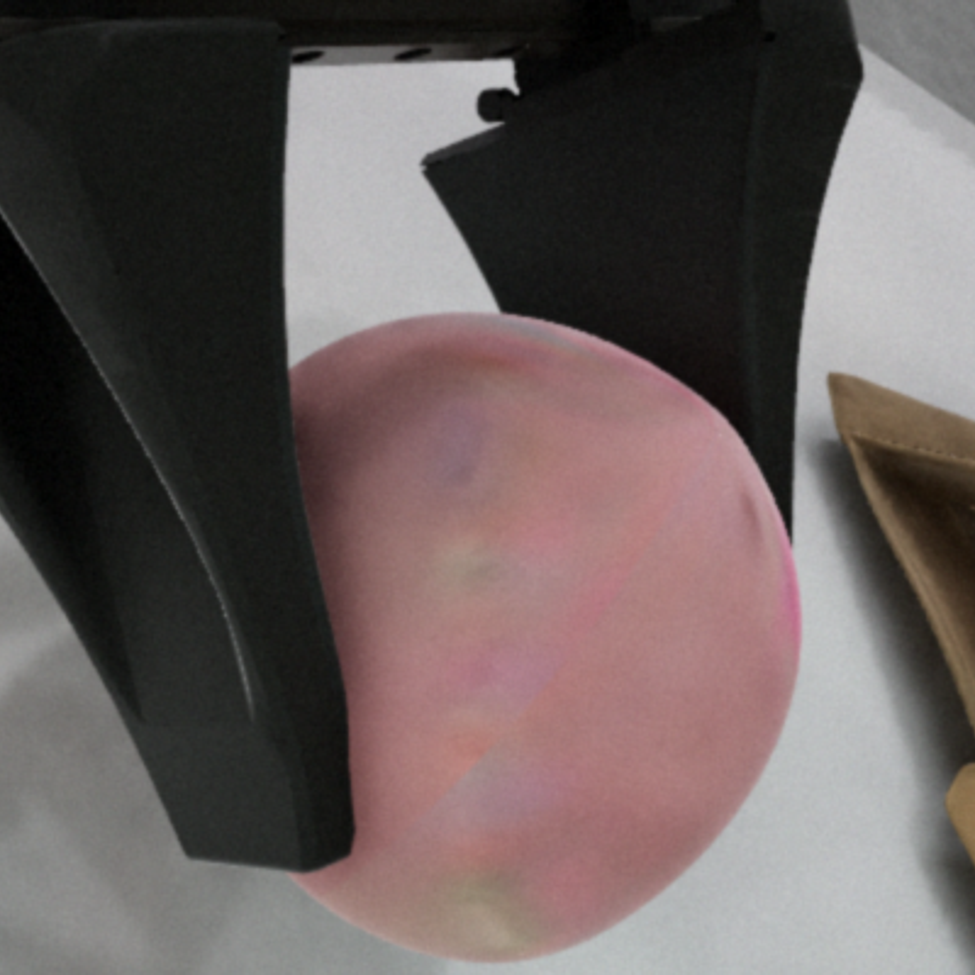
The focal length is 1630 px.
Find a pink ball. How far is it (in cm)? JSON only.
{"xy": [588, 500], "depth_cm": 14.6}
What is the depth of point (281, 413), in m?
0.14
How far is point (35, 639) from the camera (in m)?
0.21
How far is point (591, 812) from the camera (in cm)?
14.4
